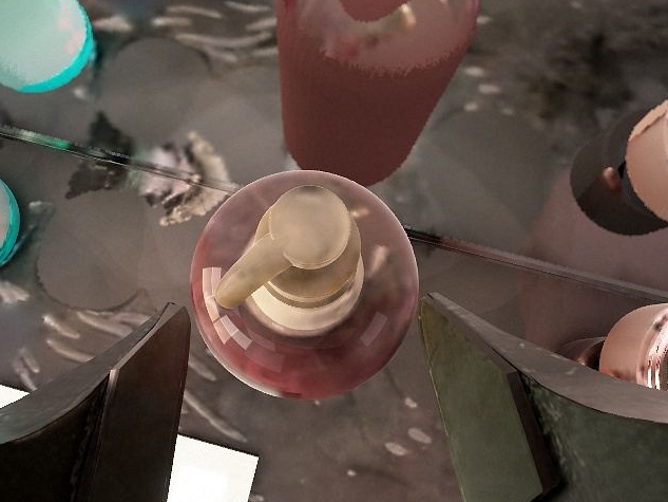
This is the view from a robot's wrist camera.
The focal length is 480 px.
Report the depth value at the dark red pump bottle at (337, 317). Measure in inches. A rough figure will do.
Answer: 7 in
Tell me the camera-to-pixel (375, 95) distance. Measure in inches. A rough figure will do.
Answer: 7 in
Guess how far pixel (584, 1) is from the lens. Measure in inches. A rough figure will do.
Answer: 5 in
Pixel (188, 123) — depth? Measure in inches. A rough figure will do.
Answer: 10 in
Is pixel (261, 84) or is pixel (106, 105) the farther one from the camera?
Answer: pixel (106, 105)
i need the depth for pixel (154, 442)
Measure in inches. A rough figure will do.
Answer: 4 in
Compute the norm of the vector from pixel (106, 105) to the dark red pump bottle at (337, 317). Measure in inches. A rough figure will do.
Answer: 7 in
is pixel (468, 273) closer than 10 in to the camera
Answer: no
